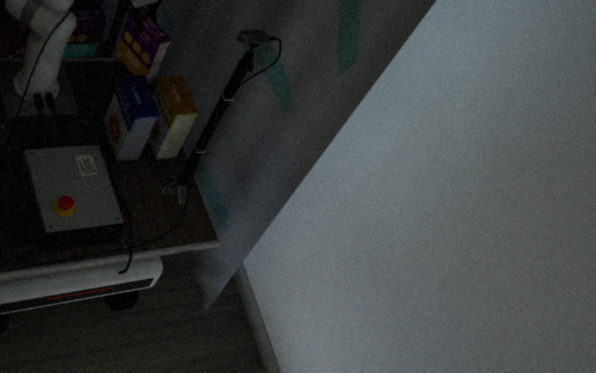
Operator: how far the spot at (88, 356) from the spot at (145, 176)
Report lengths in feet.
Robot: around 1.8 feet
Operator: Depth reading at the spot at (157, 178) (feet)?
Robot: around 7.1 feet
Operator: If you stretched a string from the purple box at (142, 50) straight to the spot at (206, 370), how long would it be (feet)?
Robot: around 3.2 feet
